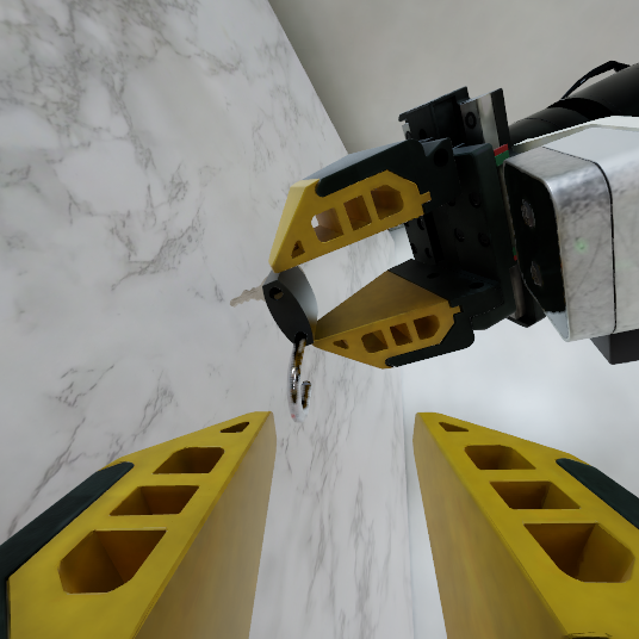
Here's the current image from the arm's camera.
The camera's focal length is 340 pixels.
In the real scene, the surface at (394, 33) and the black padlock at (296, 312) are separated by 62.6 centimetres, point to point.
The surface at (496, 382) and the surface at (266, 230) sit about 42.9 centimetres from each other.
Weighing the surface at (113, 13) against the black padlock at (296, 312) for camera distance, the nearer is the black padlock at (296, 312).
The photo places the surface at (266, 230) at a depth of 33.5 centimetres.
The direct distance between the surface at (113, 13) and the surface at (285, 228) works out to 23.7 centimetres.
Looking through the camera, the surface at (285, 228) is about 12.9 centimetres away.
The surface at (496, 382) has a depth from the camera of 52.6 centimetres.
